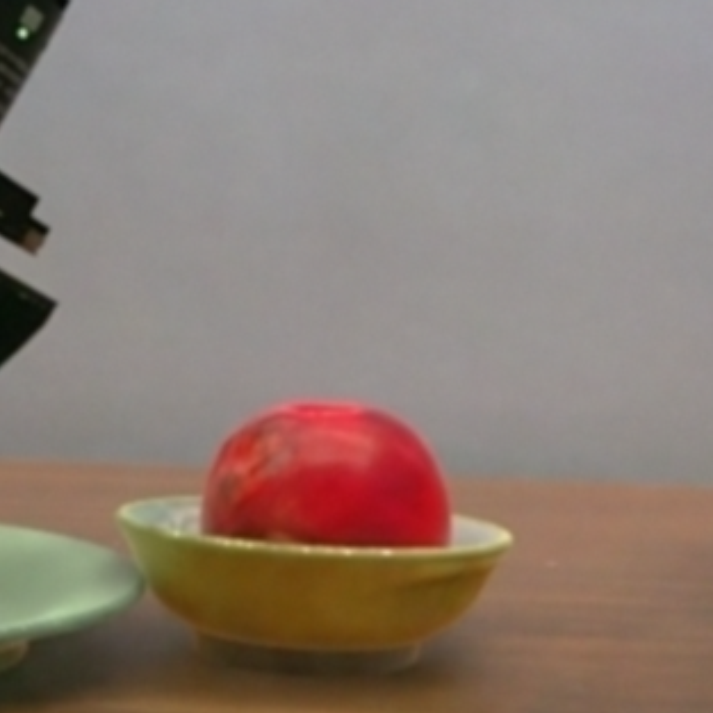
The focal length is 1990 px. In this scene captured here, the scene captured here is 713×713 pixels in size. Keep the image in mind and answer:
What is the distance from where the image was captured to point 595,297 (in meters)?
0.999

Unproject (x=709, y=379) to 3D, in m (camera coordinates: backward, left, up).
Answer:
(-1.006, -0.176, -0.012)

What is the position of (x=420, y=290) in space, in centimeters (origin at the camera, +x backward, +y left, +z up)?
(-99.5, -3.1, 3.3)

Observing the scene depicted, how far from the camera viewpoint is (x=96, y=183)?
38.73 inches

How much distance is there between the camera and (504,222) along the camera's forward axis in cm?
99.4

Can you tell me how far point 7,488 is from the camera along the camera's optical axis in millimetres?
886

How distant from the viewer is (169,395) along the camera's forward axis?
0.995 meters

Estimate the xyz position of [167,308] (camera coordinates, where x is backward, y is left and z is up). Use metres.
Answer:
(-0.991, 0.094, 0.024)

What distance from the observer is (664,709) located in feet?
1.823

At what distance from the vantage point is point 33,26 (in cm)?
55.9

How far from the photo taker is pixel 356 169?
0.989 m

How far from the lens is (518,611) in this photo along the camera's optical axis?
677 millimetres
